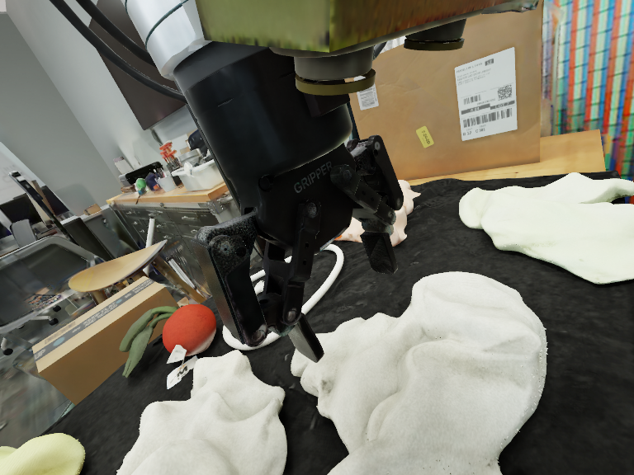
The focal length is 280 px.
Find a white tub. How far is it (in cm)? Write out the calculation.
Pixel: (205, 170)
Edges: (185, 153), (203, 189)
Span in pixels = sqrt((203 - 185)^2 + (189 - 153)^2) = 40 px
Real span ≈ 18.2 cm
Distance from the camera = focal length * real span / span in pixels = 280 * 18.2 / 40 = 127.4 cm
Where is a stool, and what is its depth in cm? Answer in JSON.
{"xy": [116, 269], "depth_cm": 130.9}
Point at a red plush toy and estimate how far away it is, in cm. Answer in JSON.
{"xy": [191, 333], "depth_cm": 40.5}
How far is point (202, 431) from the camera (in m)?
0.268
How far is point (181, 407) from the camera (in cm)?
31.3
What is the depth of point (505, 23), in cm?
51.5
